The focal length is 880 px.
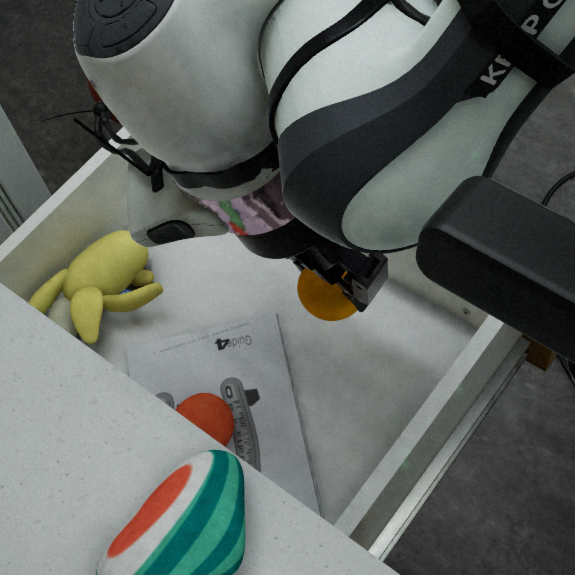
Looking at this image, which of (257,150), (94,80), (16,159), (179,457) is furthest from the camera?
(16,159)

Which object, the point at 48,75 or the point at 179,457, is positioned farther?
the point at 48,75

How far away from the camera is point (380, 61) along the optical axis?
14.87 inches

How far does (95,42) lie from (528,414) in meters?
1.24

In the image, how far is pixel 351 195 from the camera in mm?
385

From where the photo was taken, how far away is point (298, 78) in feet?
1.33

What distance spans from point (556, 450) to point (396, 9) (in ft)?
3.92

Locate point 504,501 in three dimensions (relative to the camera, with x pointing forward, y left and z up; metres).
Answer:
(1.424, -0.350, -0.345)

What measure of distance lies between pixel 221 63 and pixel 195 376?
400 mm

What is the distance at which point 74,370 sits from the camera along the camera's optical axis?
0.62 meters

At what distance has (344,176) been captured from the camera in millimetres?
381

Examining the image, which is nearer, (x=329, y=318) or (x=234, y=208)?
(x=234, y=208)

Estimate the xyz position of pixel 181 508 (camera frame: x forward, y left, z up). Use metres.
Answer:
(0.513, 0.062, -0.129)

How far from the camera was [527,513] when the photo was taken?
55.52 inches

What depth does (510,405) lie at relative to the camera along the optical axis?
4.955ft

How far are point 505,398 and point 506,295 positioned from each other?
1265 mm

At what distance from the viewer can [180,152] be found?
466 millimetres
